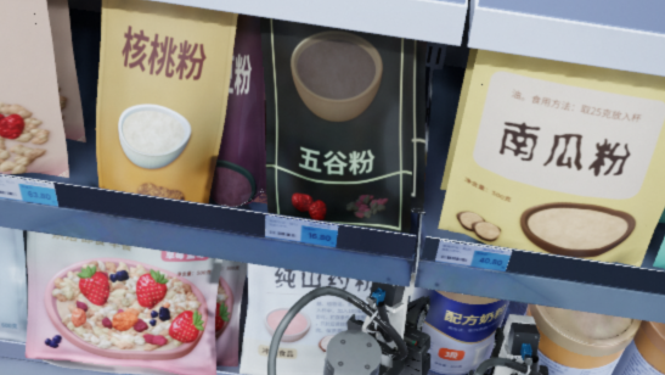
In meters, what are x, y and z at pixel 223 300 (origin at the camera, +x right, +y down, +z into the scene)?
(-0.138, 0.142, 1.102)

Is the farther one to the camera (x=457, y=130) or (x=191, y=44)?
(x=457, y=130)

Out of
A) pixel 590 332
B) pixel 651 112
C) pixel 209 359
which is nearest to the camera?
pixel 651 112

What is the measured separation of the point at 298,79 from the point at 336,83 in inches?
1.45

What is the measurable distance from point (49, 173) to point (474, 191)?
45.2 cm

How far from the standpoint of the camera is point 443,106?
1.082 metres

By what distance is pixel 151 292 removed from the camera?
104.1 cm

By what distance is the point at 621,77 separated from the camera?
78.9cm

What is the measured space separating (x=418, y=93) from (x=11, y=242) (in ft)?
1.832

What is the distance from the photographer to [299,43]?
0.809m

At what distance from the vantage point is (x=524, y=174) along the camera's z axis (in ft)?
2.761

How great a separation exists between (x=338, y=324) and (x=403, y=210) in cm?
25.6

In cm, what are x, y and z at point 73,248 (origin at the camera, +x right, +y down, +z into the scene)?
(-31.0, 7.4, 105.4)

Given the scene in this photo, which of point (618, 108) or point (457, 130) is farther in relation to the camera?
point (457, 130)

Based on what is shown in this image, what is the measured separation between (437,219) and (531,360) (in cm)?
18.7

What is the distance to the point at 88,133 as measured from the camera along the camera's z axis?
3.258ft

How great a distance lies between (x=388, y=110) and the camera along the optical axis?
82.9 cm

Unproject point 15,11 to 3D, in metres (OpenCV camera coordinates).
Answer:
(-0.294, -0.163, 0.819)

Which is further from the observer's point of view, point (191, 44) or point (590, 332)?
point (590, 332)

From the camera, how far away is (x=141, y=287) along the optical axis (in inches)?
41.03

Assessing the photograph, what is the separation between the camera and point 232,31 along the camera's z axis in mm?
810

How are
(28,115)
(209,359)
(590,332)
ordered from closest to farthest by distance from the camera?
(28,115)
(590,332)
(209,359)

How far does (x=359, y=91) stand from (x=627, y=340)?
443 mm
